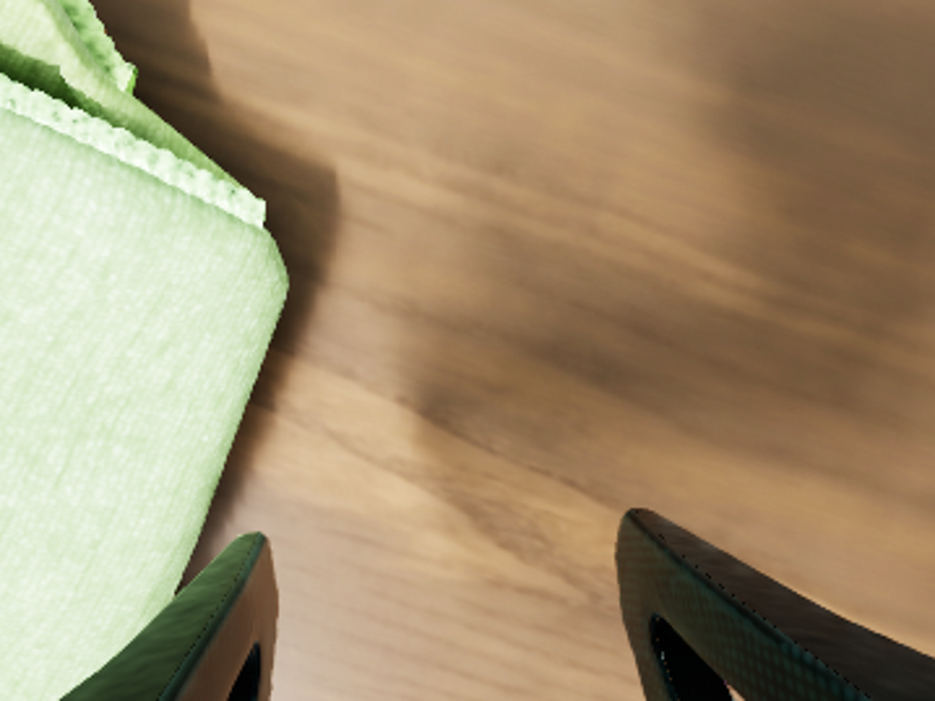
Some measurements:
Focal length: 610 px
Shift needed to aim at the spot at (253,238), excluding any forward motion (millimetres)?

33 millimeters to the left and 37 millimeters up.

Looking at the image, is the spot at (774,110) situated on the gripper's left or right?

That's right.

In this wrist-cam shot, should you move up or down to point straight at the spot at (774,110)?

It has to go up to point at the spot at (774,110).

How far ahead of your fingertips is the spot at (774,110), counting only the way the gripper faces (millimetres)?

Looks like 83 millimeters.

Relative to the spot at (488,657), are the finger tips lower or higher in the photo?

In the photo, the finger tips appear higher than the spot at (488,657).

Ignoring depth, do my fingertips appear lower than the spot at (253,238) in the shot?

Yes.

